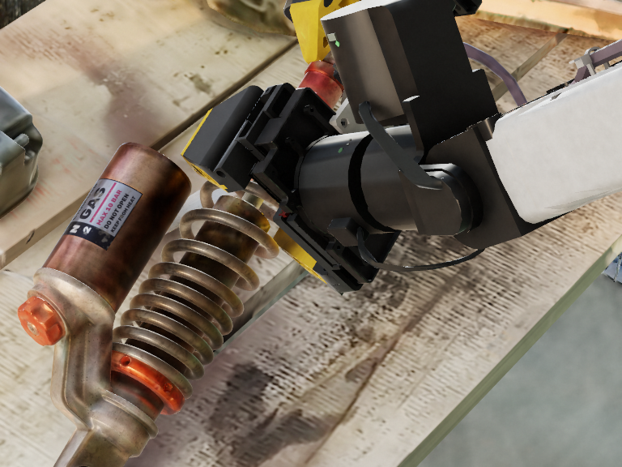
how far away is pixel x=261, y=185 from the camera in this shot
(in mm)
Roughly 1120 millimeters.

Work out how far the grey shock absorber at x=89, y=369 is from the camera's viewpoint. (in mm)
It's about 1131 millimeters away.

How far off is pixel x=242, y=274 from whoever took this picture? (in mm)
1171 millimeters or so.

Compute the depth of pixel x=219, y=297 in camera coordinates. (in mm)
About 1164 millimeters from the camera.

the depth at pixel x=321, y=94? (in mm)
Close to 1226 millimeters.

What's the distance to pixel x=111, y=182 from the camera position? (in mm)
That's 1145 millimeters.

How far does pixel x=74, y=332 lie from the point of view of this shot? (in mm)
Close to 1125 millimeters.

